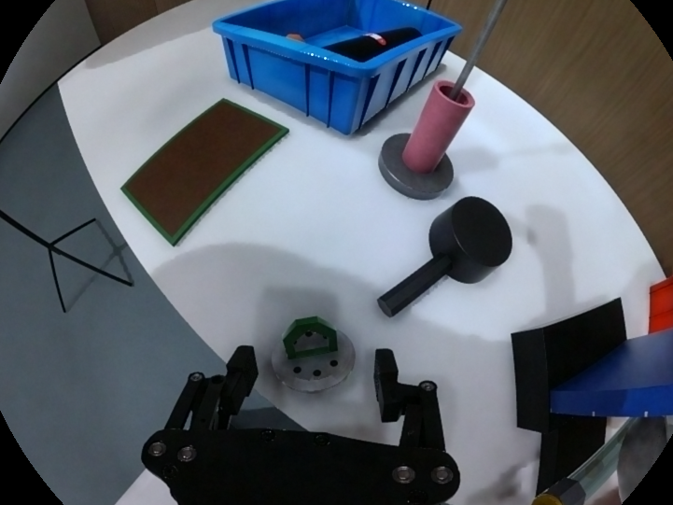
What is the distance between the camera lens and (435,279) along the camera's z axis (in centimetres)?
15.5

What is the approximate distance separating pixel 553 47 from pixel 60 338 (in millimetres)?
1625

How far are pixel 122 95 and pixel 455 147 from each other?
0.41 metres

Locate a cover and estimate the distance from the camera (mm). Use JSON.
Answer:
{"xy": [304, 350], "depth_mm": 128}

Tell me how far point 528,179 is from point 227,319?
0.30 m

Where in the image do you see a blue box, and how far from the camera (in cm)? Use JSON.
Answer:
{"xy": [336, 100], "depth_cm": 17.6}

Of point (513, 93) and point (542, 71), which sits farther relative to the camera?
point (513, 93)

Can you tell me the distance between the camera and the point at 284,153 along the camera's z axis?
0.19m

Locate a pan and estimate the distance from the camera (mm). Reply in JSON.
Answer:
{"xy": [470, 257], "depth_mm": 145}

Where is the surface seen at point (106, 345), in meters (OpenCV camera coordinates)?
(-0.818, 0.335, 0.635)

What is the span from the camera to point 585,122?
236mm

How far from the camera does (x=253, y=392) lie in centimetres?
66.8

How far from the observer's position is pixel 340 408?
133 millimetres

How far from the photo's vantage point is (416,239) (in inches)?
6.98

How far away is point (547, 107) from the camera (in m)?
0.27

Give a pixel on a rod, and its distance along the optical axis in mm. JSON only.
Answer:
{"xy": [479, 43], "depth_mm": 90}

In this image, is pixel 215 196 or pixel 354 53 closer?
pixel 215 196

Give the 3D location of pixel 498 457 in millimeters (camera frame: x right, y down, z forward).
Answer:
(117, 152, 123)

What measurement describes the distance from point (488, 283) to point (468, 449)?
122 mm

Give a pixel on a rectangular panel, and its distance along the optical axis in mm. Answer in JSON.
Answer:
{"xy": [235, 146], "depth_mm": 187}

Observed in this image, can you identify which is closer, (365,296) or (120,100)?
(365,296)

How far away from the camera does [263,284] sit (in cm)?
15.6

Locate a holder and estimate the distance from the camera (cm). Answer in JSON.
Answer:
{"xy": [413, 172], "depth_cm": 18.4}
